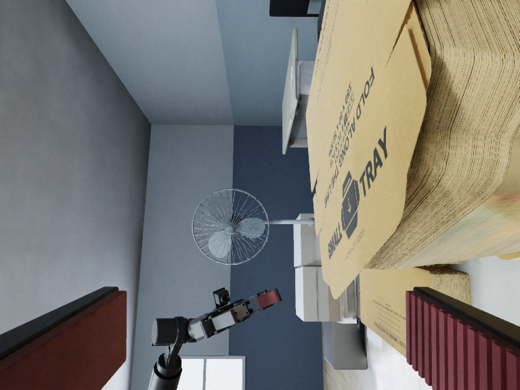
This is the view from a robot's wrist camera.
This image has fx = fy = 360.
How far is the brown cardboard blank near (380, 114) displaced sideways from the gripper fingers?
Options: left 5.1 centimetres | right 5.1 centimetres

right 5.1 centimetres

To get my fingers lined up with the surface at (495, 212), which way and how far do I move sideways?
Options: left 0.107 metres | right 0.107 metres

right 0.107 metres

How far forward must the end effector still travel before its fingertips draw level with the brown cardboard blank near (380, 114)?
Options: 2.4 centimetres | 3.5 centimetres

3.5 centimetres

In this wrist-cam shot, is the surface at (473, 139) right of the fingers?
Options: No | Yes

Yes

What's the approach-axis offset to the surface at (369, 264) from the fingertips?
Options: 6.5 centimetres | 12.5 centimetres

12.5 centimetres

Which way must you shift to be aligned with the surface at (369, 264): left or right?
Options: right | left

right

